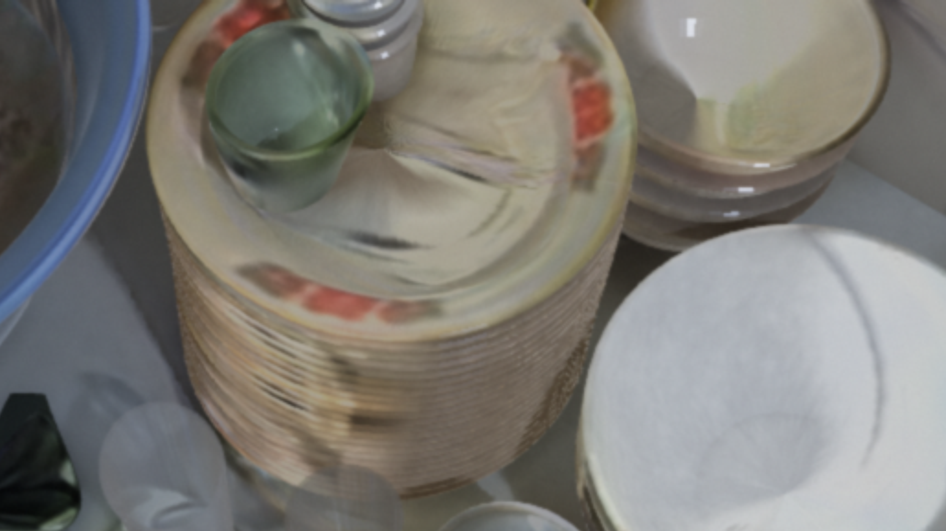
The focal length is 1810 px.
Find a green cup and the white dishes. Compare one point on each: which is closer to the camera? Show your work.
Green cup: at (269, 103), depth ~ 75.3 cm
White dishes: at (774, 397), depth ~ 84.9 cm
Comparison: 75.3 < 84.9
Closer to the camera: green cup
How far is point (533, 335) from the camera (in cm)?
73.4
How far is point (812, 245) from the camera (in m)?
0.818
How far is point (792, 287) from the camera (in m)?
0.832
